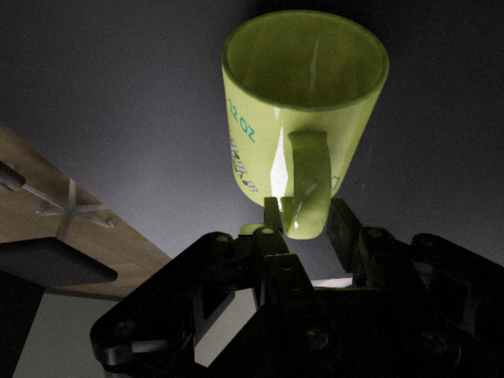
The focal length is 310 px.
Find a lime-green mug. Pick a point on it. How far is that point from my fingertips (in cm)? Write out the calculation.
Where the fingertips would meet: at (302, 214), depth ≈ 17.0 cm
Lime-green mug: at (302, 130), depth ≈ 14.7 cm
Ahead = object depth − fingertip depth = 14.7 − 17.0 = -2.3 cm
Right of the fingertips ≈ -0.4 cm
Down from the fingertips ≈ -4.2 cm
Distance = √(ahead² + right² + down²) = √((-2.3)² + (-0.4)² + (-4.2)²) = 4.8 cm
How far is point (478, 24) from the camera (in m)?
0.190
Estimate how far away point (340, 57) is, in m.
0.192
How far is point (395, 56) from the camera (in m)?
0.209
